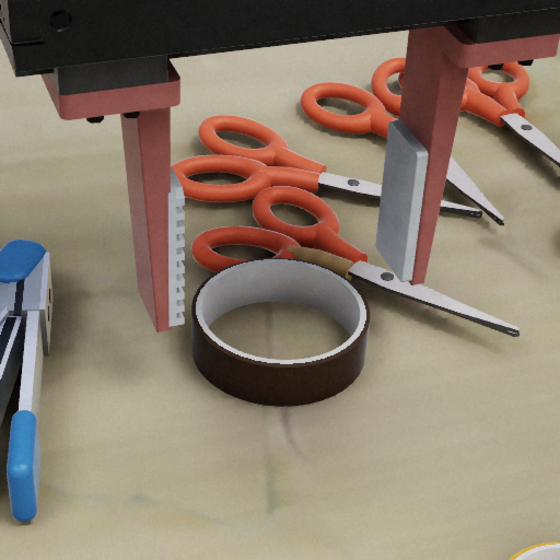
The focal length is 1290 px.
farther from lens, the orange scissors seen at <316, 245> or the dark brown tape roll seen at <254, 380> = orange scissors
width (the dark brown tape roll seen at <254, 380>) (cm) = 4.7
